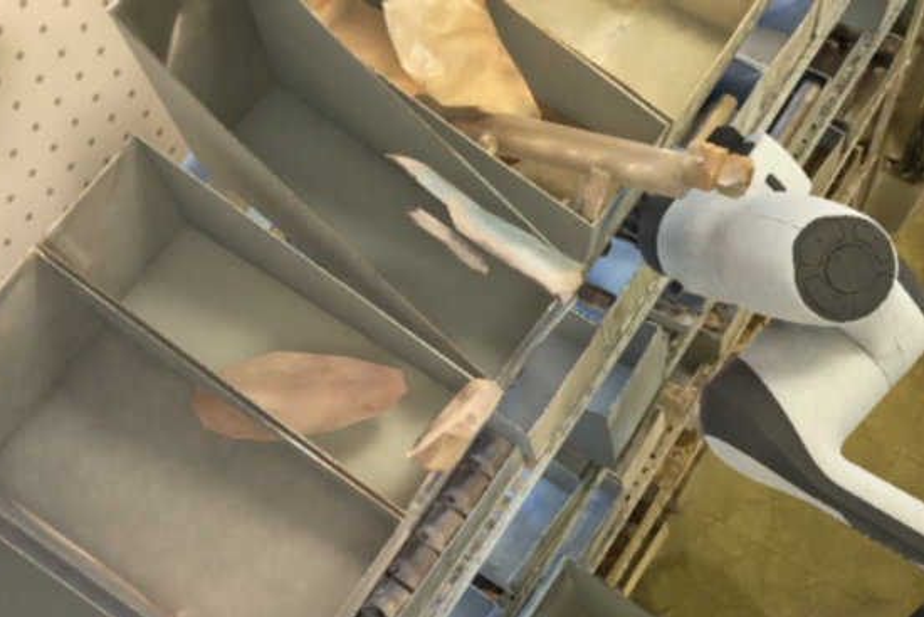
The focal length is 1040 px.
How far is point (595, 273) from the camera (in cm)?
108.9
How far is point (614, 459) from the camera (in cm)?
120.9
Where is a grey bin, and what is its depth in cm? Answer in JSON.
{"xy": [89, 387], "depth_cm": 79.9}
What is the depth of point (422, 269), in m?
0.81
